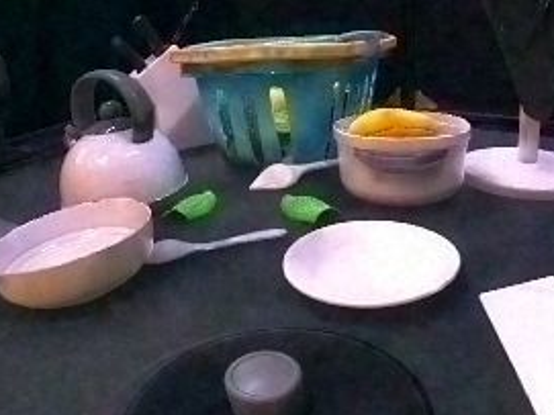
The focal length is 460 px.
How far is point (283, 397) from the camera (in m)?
0.134
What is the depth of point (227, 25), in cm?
80.6
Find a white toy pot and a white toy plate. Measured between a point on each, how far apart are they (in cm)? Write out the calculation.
White toy pot: pixel (416, 176), depth ≈ 33.9 cm
White toy plate: pixel (381, 250), depth ≈ 28.5 cm
Difference in the image plane ≈ 5.7 cm
Depth difference = 33.9 - 28.5 = 5.4 cm
Total distance = sqrt(difference in the image plane^2 + depth difference^2) = sqrt(5.7^2 + 5.4^2) = 7.9 cm
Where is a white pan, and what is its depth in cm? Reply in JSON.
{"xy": [41, 248], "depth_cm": 28.5}
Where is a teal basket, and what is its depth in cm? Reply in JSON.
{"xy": [305, 107], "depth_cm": 40.8}
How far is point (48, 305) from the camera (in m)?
0.212
